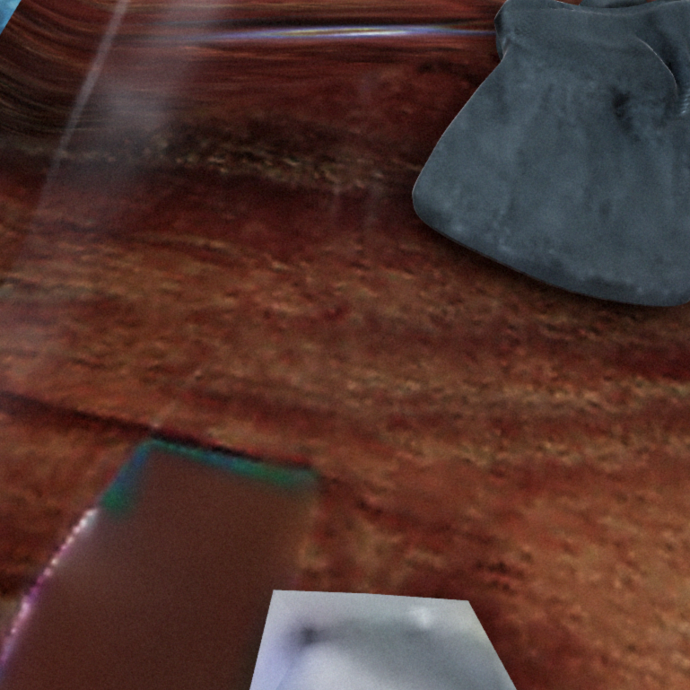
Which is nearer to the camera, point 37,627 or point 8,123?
point 37,627

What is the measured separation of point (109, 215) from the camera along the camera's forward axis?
0.27 m

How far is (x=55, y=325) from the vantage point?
9.59 inches

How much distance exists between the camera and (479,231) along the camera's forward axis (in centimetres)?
23.3

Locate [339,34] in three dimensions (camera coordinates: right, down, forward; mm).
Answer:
(-3, -171, 308)

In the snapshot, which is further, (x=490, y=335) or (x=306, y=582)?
(x=490, y=335)

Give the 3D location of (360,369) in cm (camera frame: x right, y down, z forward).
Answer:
(0.6, 1.0, 23.3)

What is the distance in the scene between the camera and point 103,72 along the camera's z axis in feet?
0.98

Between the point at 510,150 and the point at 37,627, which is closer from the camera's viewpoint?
the point at 37,627

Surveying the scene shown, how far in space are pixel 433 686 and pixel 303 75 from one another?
11.02 inches

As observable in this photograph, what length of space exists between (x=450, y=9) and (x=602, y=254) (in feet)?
0.59

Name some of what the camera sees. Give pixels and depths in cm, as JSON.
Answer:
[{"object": "dark grey pouch", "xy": [598, 155], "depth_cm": 24.6}]

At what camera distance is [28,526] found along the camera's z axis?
8.34 inches

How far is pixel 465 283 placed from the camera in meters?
0.25

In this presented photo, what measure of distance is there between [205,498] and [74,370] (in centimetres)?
7.9

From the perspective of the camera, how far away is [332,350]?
0.777 ft

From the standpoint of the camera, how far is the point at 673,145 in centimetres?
24.8

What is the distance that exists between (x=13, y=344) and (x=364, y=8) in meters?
0.25
